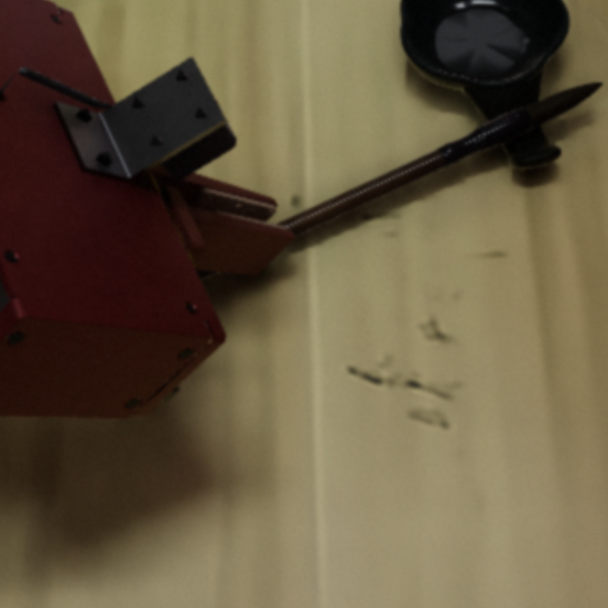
less depth (the black ink pot located at (468,45) vs the surface at (115,380)): surface at (115,380)
the surface at (226,72) rearward offset from the surface at (117,393) (inches): 6.3
the surface at (310,27) rearward offset from the surface at (186,524) (inches): 4.0
